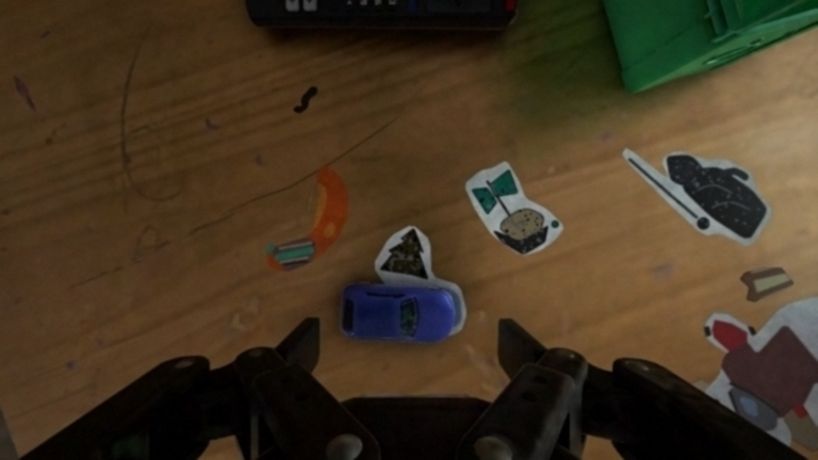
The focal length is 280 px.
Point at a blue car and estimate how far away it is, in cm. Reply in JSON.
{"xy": [369, 315], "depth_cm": 15.2}
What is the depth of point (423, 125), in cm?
17.2
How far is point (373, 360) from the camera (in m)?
0.17
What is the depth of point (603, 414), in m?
0.08
